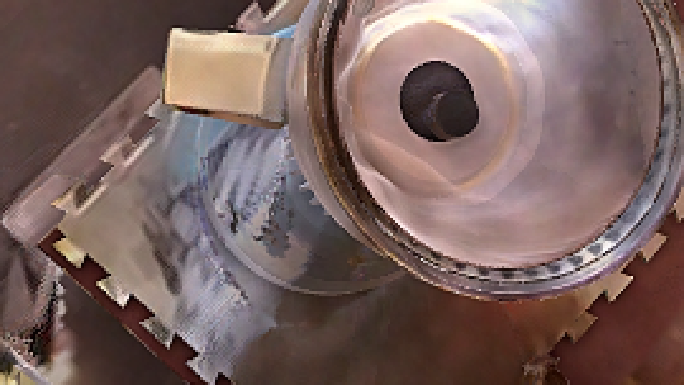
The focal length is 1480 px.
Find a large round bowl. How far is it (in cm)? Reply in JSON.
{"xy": [576, 31], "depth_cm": 125.3}
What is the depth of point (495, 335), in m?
1.712
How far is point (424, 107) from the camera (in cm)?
127.2
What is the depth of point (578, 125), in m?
1.257
